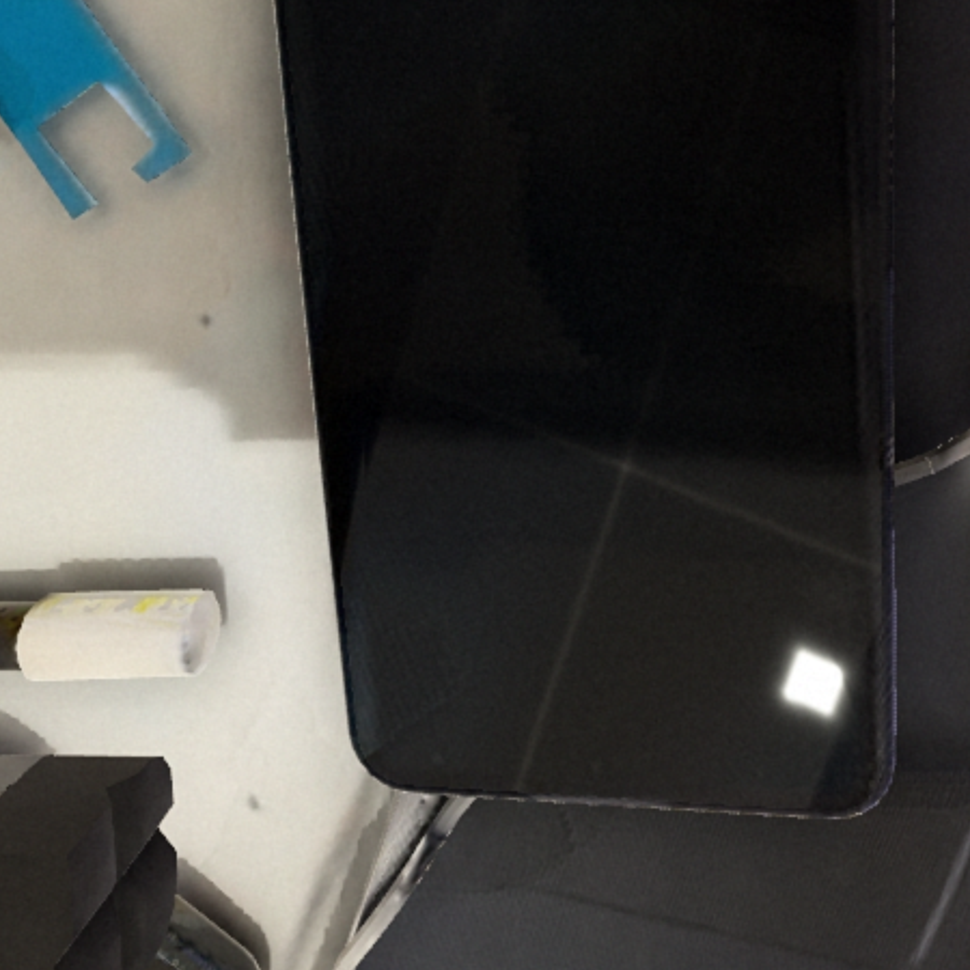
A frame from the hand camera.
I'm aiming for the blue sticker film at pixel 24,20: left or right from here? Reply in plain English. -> Relative to my fingers, the blue sticker film at pixel 24,20 is on my left.
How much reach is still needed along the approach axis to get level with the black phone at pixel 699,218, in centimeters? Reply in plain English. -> The remaining forward travel before the fingers are even with the black phone at pixel 699,218 is 3.8 centimeters.
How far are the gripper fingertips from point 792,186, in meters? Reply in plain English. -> Point 792,186 sits 0.075 meters from the gripper's fingertips.
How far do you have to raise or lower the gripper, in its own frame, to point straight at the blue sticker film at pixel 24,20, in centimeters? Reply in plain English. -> The gripper's vertical error to the blue sticker film at pixel 24,20, expressed in its own frame, is 8.6 centimeters up.
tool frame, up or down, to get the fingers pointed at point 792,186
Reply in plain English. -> In the end effector's frame, pointing straight at point 792,186 requires the gripper to move up.
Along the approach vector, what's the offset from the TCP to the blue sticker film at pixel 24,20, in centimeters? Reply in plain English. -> Projected onto the approach axis, the distance from the fingertips to the blue sticker film at pixel 24,20 comes to 5.5 centimeters.
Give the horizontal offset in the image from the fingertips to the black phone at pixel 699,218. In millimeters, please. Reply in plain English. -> Measured sideways from the fingers, the position of the black phone at pixel 699,218 is 14 millimeters to the right.
